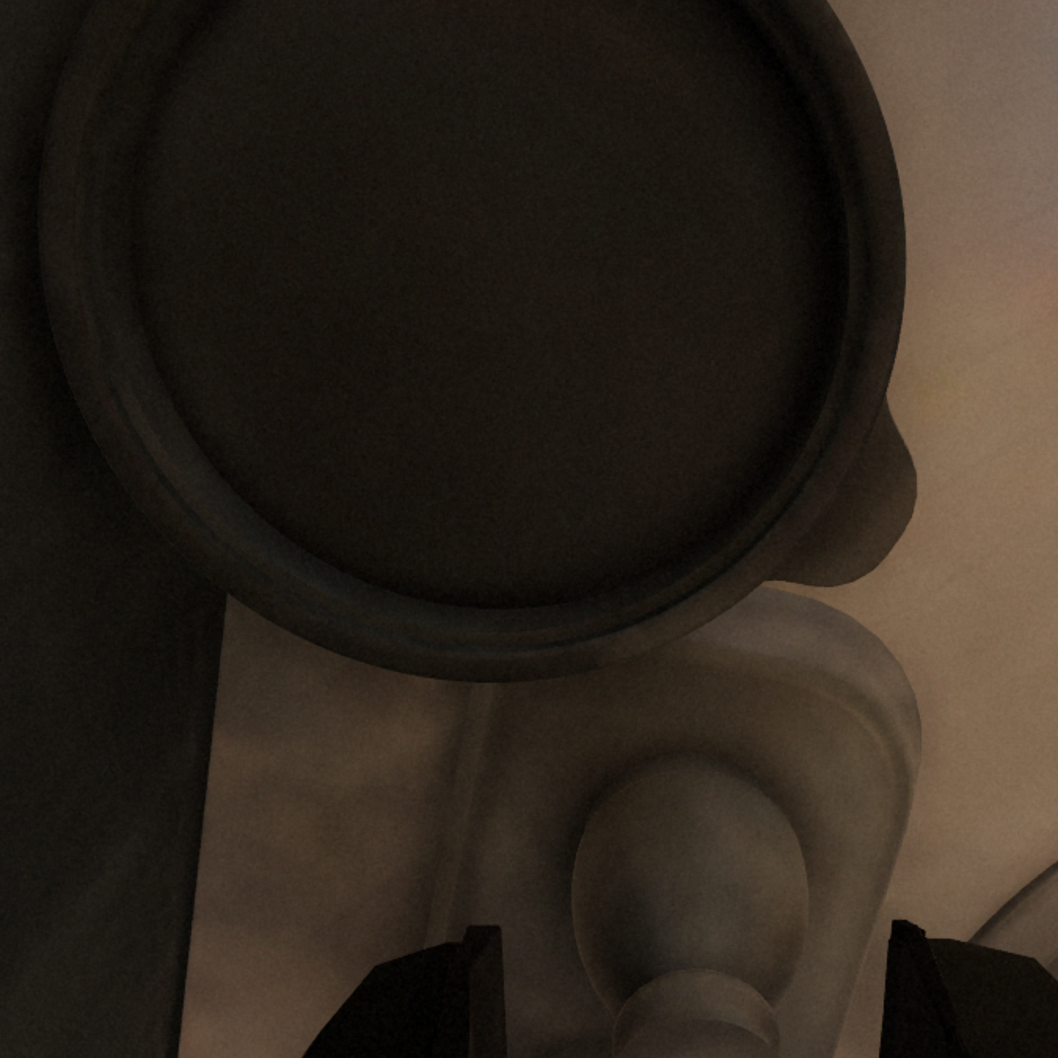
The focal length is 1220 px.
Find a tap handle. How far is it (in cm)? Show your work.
Position in the image: (705, 915)
Edges: (574, 937), (806, 937)
Apparent size = 806 - 574 = 232 px
True size ≈ 2.6 cm
Depth = focal length · true size / apparent size = 1220 · 2.6 / 232 = 13.7 cm
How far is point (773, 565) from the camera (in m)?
0.099
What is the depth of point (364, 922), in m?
0.176
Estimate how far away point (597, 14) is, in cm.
9.2
